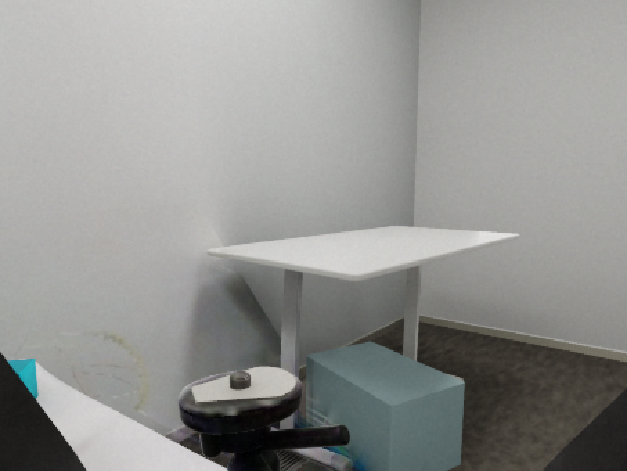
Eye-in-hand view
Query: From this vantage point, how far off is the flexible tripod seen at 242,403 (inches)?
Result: 4.5 in
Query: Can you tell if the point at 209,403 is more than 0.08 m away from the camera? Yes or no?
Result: yes
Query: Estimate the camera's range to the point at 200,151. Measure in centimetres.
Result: 162.1 cm
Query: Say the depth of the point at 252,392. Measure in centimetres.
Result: 11.9 cm
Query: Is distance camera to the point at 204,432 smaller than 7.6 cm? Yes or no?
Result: no
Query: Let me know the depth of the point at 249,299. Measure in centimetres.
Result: 189.0 cm
